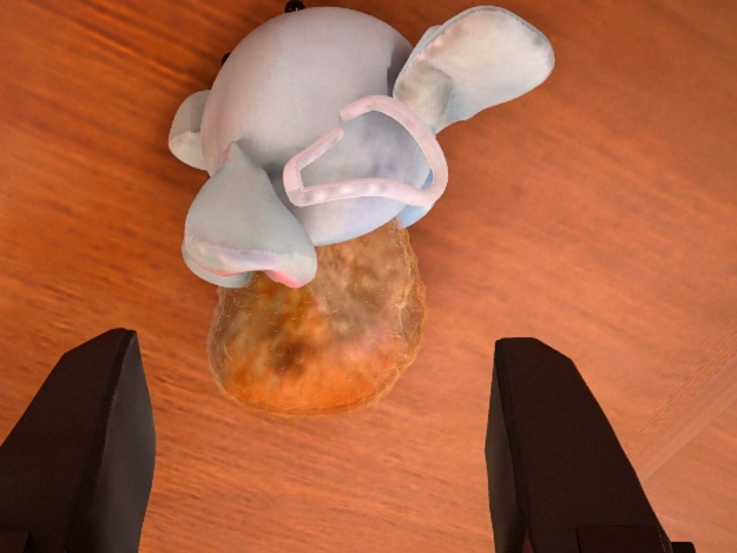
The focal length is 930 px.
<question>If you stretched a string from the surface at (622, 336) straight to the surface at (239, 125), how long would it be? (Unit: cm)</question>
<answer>~11.0 centimetres</answer>
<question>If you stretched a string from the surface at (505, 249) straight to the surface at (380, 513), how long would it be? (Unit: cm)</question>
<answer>~9.0 centimetres</answer>
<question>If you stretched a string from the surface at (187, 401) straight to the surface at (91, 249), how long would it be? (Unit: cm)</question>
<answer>~4.7 centimetres</answer>
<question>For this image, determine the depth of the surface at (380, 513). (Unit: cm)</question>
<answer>Its depth is about 24.6 centimetres.</answer>
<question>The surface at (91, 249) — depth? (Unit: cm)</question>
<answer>Looks like 19.4 centimetres.</answer>
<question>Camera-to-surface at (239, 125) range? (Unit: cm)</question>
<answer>That's 13.5 centimetres.</answer>
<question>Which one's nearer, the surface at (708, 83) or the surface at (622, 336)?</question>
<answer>I'd say the surface at (708, 83).</answer>
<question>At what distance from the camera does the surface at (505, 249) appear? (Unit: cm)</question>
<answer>Roughly 19.3 centimetres from the viewpoint.</answer>
